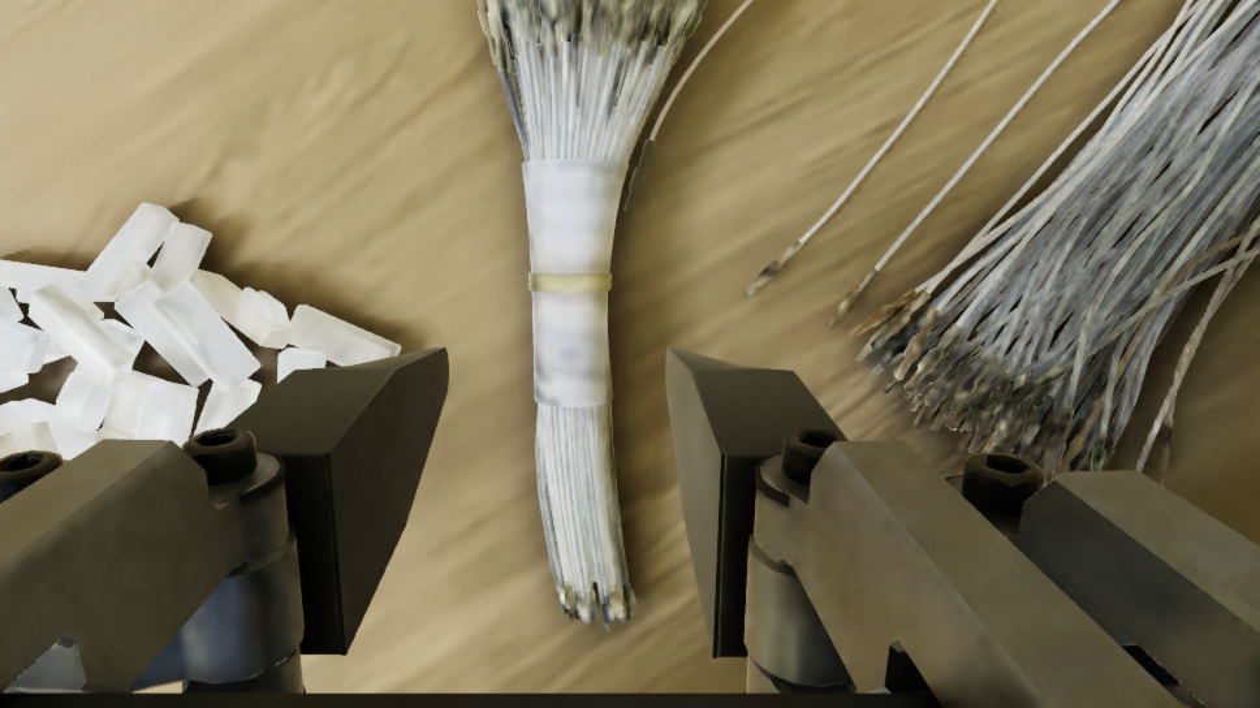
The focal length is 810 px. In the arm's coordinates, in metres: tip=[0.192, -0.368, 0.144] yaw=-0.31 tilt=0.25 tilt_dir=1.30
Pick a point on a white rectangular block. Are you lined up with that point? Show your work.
White rectangular block: at (193, 309)
Going straight down, the gripper lands at: (567, 345)
Gap right in the image ≈ -0.083 m
Gap up in the image ≈ 0.008 m
Image right, in the arm's axes = (cos(yaw), sin(yaw)) = (cos(-0.31), sin(-0.31)) = (0.952, -0.305)
Image up, in the arm's axes = (-sin(yaw), cos(yaw)) = (0.305, 0.952)
Move = gap right × image right + gap up × image up = -0.083 × (0.952, -0.305) + 0.008 × (0.305, 0.952) = (-0.077, 0.033) m
New position = tip + move = (0.192, -0.368) + (-0.077, 0.033) = (0.115, -0.335) m
Distance to move = √((-0.077)² + 0.033²) = 0.084 m
Lined up (within 0.02 m)? 0.084 ≥ 0.02, so no
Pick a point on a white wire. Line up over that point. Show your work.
White wire: at (918, 376)
Going straight down, the gripper lands at: (567, 345)
Gap right in the image ≈ 0.079 m
Gap up in the image ≈ -0.006 m
Image right, in the arm's axes = (cos(yaw), sin(yaw)) = (cos(-0.31), sin(-0.31)) = (0.952, -0.305)
Image up, in the arm's axes = (-sin(yaw), cos(yaw)) = (0.305, 0.952)
Move = gap right × image right + gap up × image up = 0.079 × (0.952, -0.305) + (-0.006) × (0.305, 0.952) = (0.073, -0.030) m
New position = tip + move = (0.192, -0.368) + (0.073, -0.030) = (0.265, -0.398) m
Distance to move = √(0.073² + (-0.030)²) = 0.079 m
Already lined up (within 0.02 m)? 0.079 ≥ 0.02, so no
